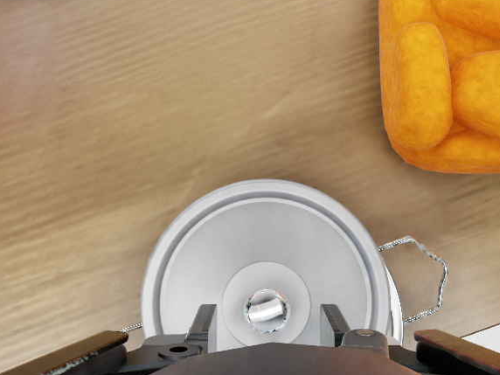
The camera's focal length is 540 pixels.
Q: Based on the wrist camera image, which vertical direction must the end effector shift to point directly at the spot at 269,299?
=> up
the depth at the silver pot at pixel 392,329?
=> 215 millimeters
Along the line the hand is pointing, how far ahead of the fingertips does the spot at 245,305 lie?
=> 12 millimeters
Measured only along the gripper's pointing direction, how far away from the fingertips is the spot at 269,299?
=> 10 millimeters
